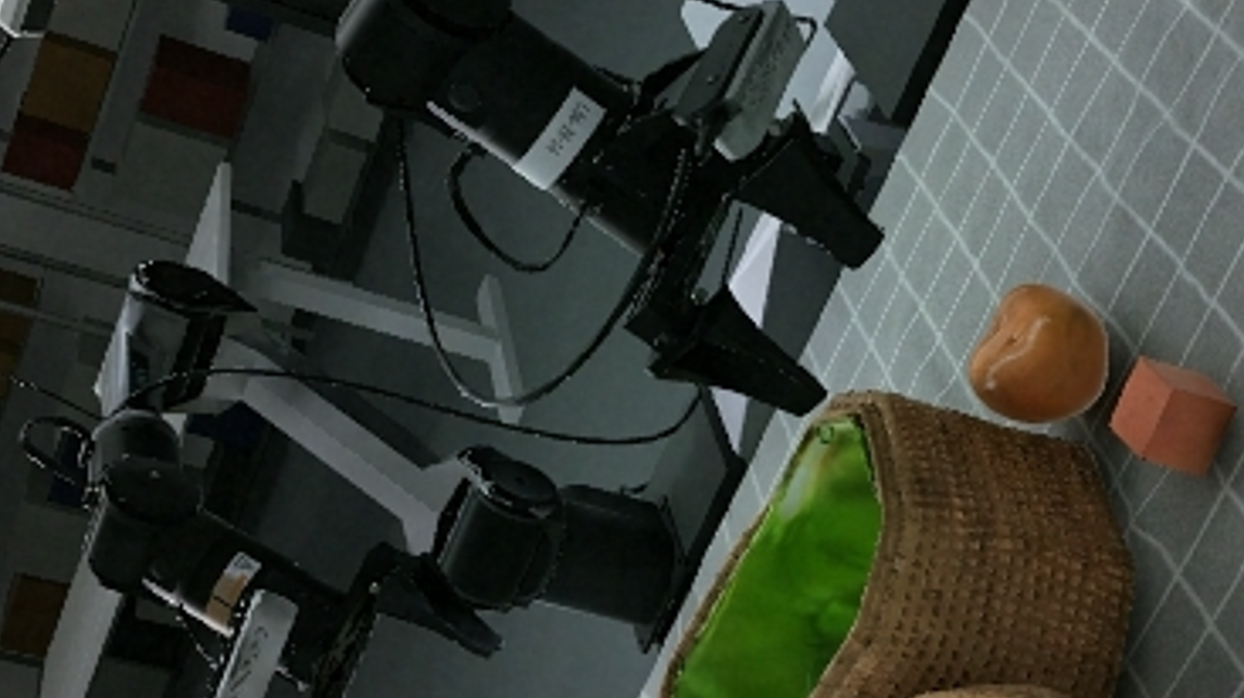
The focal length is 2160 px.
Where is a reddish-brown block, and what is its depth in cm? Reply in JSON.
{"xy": [1198, 421], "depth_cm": 93.0}
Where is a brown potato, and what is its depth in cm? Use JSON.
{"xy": [1035, 350], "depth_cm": 100.1}
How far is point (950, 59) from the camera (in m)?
1.320
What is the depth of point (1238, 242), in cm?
96.9
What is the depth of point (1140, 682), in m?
0.942
